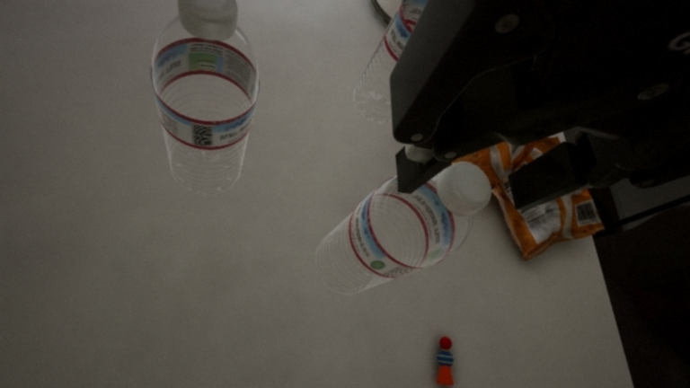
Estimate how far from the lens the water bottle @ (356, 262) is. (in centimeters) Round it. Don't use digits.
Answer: Twenty-six centimetres
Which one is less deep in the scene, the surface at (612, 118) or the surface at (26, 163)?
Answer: The surface at (612, 118)
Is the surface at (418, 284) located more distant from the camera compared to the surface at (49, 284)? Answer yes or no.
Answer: Yes
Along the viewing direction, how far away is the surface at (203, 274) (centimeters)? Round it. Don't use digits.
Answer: Thirty-one centimetres
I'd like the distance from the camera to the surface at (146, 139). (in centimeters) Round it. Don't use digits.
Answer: Thirty-three centimetres
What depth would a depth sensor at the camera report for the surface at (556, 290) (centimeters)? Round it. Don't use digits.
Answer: Forty-three centimetres
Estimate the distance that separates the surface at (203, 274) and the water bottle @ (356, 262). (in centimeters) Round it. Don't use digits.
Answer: Fourteen centimetres
